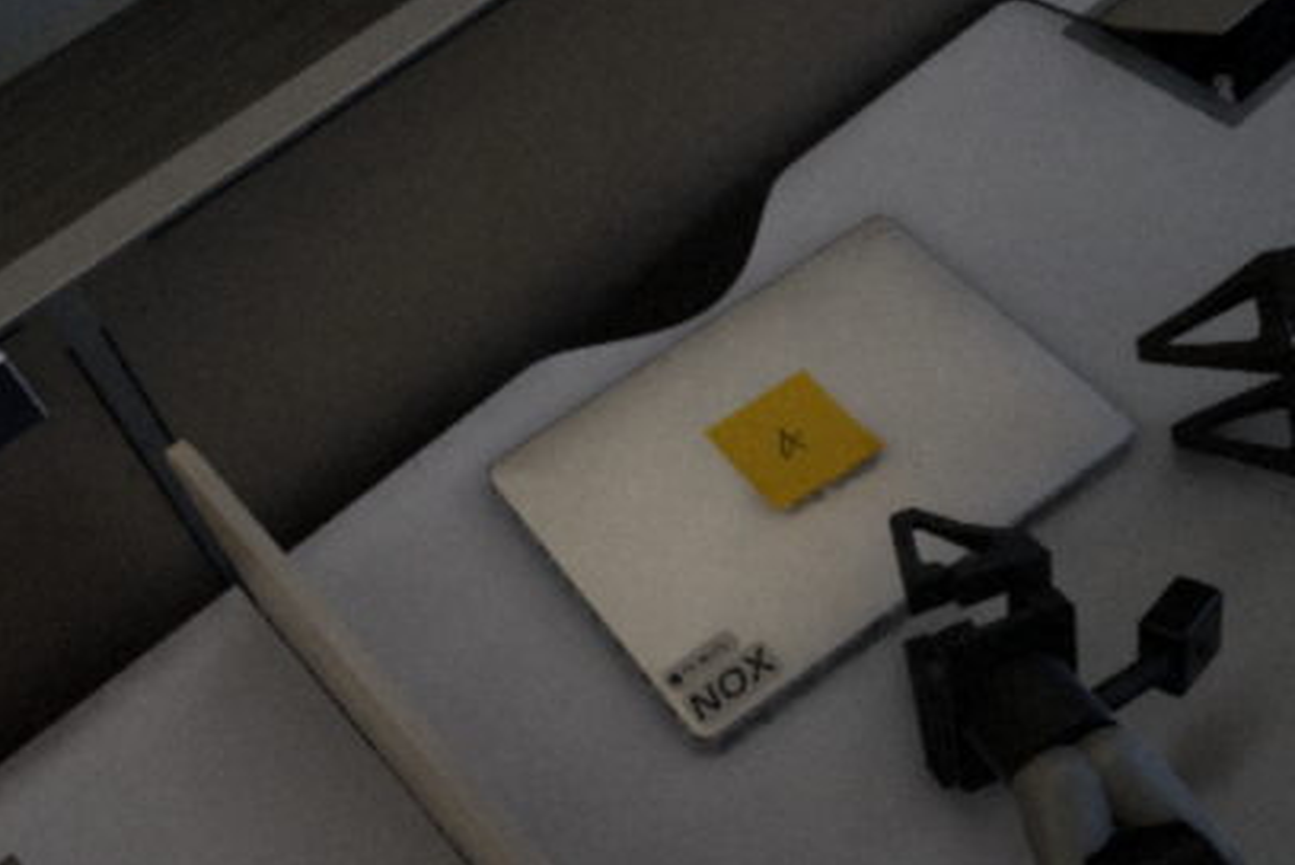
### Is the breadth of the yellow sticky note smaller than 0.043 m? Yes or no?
No.

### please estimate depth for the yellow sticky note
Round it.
Around 0.83 m.

